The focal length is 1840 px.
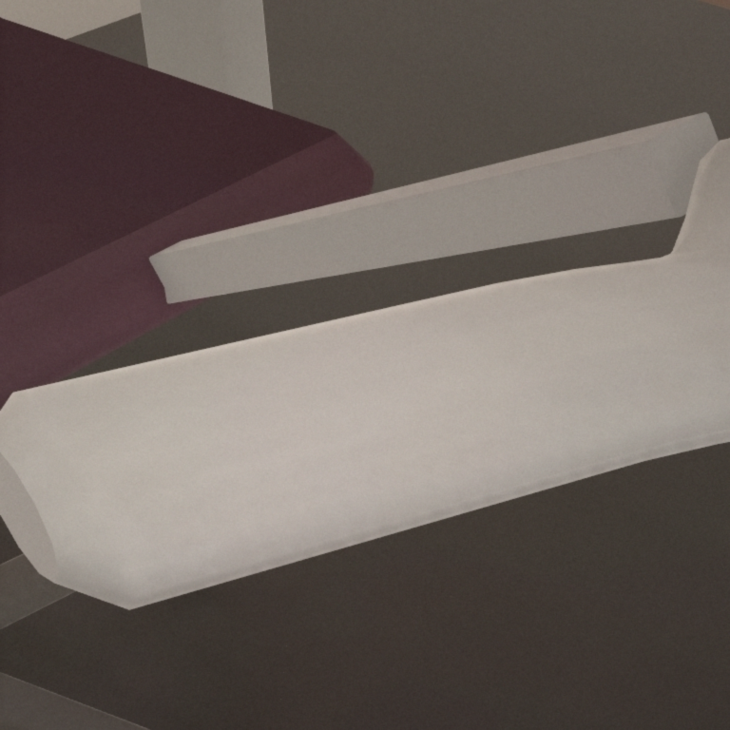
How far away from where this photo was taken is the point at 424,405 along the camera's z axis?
0.380 m

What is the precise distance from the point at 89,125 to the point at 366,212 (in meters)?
0.349

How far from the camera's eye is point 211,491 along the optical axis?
354 millimetres

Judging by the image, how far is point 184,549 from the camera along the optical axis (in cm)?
34.6

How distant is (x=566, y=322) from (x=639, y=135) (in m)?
0.168

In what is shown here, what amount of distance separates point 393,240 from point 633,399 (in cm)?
30.5

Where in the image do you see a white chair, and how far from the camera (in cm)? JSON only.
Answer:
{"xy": [595, 388], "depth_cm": 39.5}

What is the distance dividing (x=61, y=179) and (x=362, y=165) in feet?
0.563

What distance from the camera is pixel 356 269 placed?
2.380ft

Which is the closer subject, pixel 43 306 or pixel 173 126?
pixel 43 306

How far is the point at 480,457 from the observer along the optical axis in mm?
376

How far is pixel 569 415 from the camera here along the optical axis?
388mm

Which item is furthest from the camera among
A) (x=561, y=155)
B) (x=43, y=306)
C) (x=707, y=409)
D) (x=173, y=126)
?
(x=173, y=126)

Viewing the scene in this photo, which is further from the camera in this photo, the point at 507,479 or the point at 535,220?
the point at 535,220

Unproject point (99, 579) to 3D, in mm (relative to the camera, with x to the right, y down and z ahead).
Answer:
(-50, 40, 344)

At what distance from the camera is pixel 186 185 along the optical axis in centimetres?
94.5

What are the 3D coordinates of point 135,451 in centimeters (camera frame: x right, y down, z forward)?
(-4.5, 1.7, 35.9)

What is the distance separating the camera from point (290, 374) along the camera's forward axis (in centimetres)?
38.6
